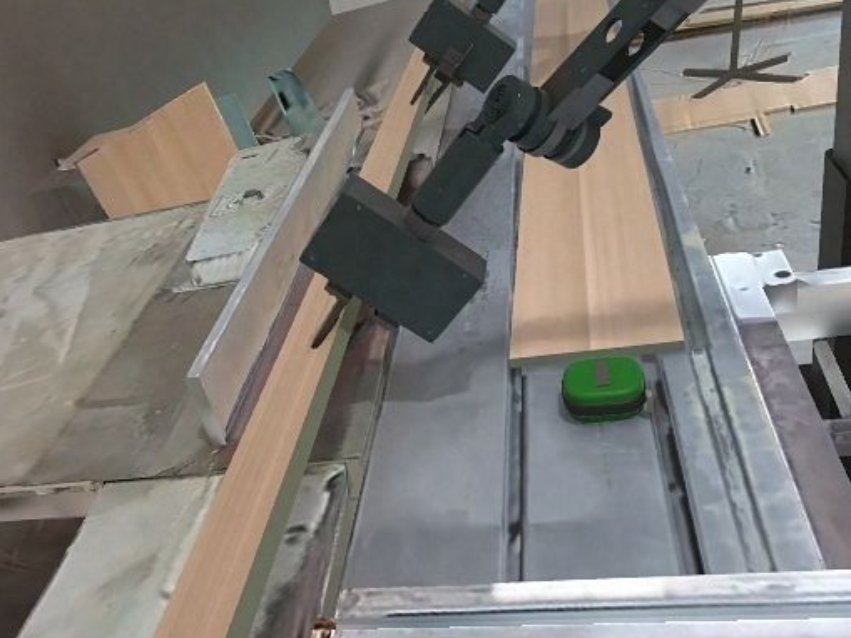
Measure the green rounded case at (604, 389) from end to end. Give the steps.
Physical span ≈ 7.3 cm
Opposite edges: (561, 394), (645, 385)
Span in the image = √((645 - 561)² + (394 - 385)²) = 84 px
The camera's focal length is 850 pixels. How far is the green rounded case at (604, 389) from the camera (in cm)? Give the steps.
Depth = focal length · physical span / span in the image = 850 · 7.3 / 84 = 73.9 cm
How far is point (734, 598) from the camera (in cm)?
51.9
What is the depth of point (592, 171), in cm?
121.7
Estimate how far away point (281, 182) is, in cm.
143.9
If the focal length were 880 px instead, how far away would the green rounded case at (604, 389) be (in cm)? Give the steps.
Depth = focal length · physical span / span in the image = 880 · 7.3 / 84 = 76.5 cm
